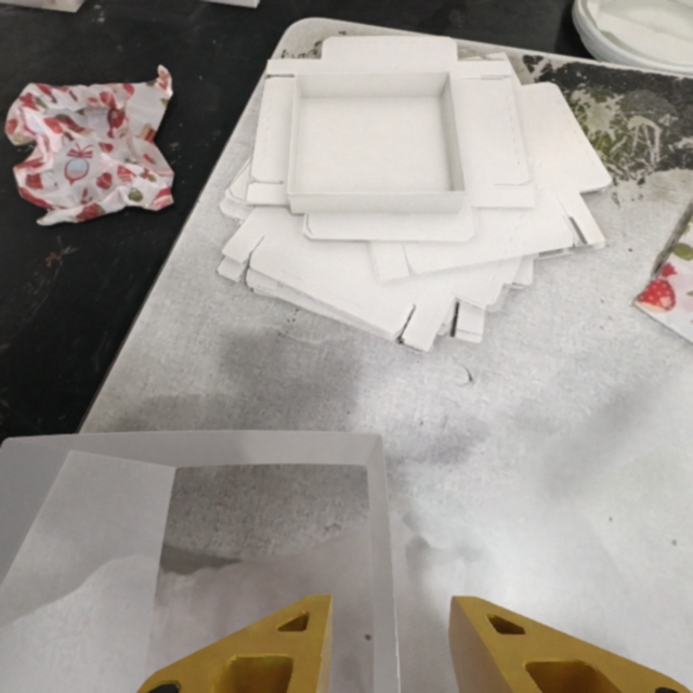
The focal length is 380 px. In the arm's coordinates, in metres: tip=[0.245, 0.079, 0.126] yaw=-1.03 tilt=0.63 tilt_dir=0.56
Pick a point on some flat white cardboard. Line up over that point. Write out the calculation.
Flat white cardboard: at (349, 273)
Going straight down, the gripper lands at: (369, 552)
Gap right in the image ≈ -0.009 m
Gap up in the image ≈ 0.144 m
Image right, in the arm's axes = (cos(yaw), sin(yaw)) = (cos(-1.03), sin(-1.03)) = (0.515, -0.857)
Image up, in the arm's axes = (-sin(yaw), cos(yaw)) = (0.857, 0.515)
Move = gap right × image right + gap up × image up = -0.009 × (0.515, -0.857) + 0.144 × (0.857, 0.515) = (0.119, 0.082) m
New position = tip + move = (0.245, 0.079) + (0.119, 0.082) = (0.364, 0.161) m
Length of the move = √(0.119² + 0.082²) = 0.145 m
Lined up already (within 0.02 m)? 0.145 ≥ 0.02, so no
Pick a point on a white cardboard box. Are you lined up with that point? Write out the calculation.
White cardboard box: at (376, 115)
Going straight down, the gripper lands at: (369, 552)
Gap right in the image ≈ 0.010 m
Gap up in the image ≈ 0.266 m
Image right, in the arm's axes = (cos(yaw), sin(yaw)) = (cos(-1.03), sin(-1.03)) = (0.515, -0.857)
Image up, in the arm's axes = (-sin(yaw), cos(yaw)) = (0.857, 0.515)
Move = gap right × image right + gap up × image up = 0.010 × (0.515, -0.857) + 0.266 × (0.857, 0.515) = (0.233, 0.128) m
New position = tip + move = (0.245, 0.079) + (0.233, 0.128) = (0.478, 0.207) m
Length of the move = √(0.233² + 0.128²) = 0.266 m
Lined up (within 0.02 m)? 0.266 ≥ 0.02, so no
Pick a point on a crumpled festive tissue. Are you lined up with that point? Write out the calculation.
Crumpled festive tissue: at (99, 164)
Going straight down, the gripper lands at: (369, 552)
Gap right in the image ≈ -0.191 m
Gap up in the image ≈ 0.250 m
Image right, in the arm's axes = (cos(yaw), sin(yaw)) = (cos(-1.03), sin(-1.03)) = (0.515, -0.857)
Image up, in the arm's axes = (-sin(yaw), cos(yaw)) = (0.857, 0.515)
Move = gap right × image right + gap up × image up = -0.191 × (0.515, -0.857) + 0.250 × (0.857, 0.515) = (0.116, 0.292) m
New position = tip + move = (0.245, 0.079) + (0.116, 0.292) = (0.361, 0.371) m
Length of the move = √(0.116² + 0.292²) = 0.314 m
Lined up (within 0.02 m)? 0.314 ≥ 0.02, so no
